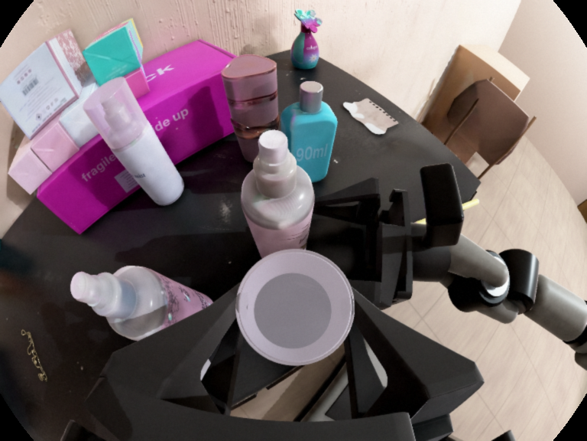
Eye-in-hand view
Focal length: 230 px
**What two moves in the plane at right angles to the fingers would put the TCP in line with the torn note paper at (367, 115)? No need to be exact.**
right: 12 centimeters, then up: 10 centimeters

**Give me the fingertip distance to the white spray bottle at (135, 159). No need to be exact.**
21 centimeters

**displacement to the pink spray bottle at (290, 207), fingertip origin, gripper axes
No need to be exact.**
left: 0 centimeters, then up: 3 centimeters, then forward: 4 centimeters

